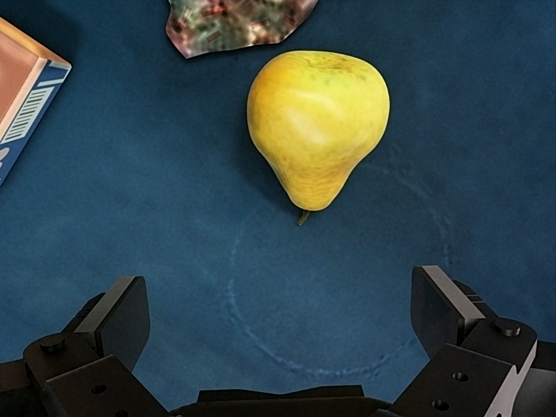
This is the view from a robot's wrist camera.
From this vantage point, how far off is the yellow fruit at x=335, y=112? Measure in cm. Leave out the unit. 21.3
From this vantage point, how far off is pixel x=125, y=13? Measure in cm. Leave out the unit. 26.4
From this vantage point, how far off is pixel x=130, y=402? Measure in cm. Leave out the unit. 7.4
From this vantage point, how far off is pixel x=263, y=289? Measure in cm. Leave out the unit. 31.1
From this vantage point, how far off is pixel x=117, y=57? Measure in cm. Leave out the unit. 26.9
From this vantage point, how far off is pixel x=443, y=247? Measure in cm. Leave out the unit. 31.7
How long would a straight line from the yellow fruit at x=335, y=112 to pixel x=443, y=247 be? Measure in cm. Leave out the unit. 15.4
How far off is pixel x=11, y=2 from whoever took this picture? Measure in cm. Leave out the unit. 25.8
